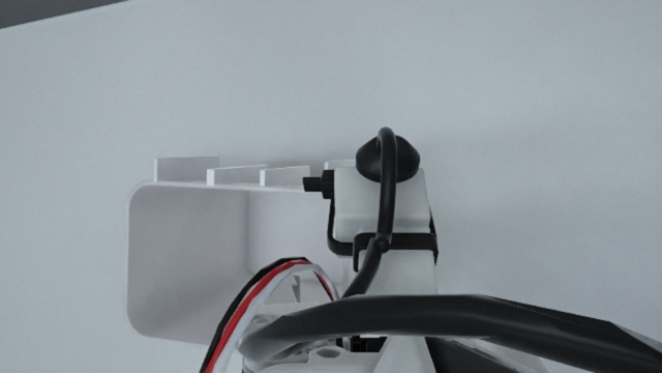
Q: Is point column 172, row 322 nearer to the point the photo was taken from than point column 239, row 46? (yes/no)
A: yes
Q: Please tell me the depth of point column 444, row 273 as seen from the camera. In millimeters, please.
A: 303 mm
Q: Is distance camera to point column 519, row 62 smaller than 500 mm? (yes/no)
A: yes
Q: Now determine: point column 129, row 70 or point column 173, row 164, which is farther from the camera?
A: point column 129, row 70
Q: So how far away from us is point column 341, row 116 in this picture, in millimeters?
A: 315 mm
